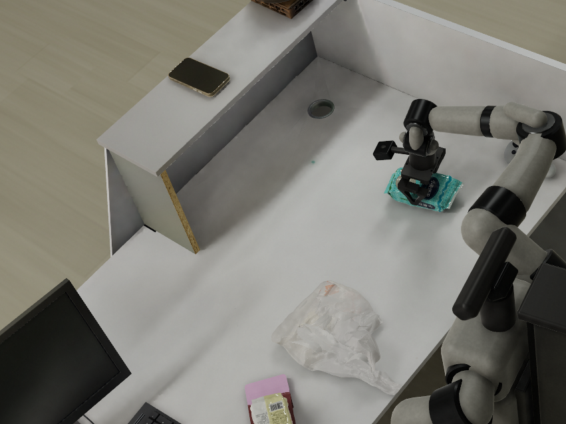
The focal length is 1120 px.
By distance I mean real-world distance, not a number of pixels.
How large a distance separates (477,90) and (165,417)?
1.027 m

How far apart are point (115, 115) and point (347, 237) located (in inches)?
70.16

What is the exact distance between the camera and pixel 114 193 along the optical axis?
256.7 centimetres

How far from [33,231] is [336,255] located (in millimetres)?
1618

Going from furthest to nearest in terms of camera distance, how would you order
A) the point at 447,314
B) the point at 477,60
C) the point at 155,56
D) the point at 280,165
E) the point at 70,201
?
the point at 155,56 > the point at 70,201 > the point at 280,165 > the point at 477,60 > the point at 447,314

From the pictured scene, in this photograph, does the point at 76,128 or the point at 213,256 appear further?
the point at 76,128

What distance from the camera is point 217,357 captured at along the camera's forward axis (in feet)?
7.871

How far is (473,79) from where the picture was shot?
8.418 ft

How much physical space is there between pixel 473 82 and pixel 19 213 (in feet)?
6.243

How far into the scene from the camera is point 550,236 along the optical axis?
281.1 centimetres

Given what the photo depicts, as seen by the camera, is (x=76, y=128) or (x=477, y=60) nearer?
(x=477, y=60)

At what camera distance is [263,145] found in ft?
9.117

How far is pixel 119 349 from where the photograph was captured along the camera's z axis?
2468 mm

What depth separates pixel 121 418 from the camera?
2.351 meters

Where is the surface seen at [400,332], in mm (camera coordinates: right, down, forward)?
(247, 253, 2342)

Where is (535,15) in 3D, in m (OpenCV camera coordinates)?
(0.899, -0.699, 3.967)

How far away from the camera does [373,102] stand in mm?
2797
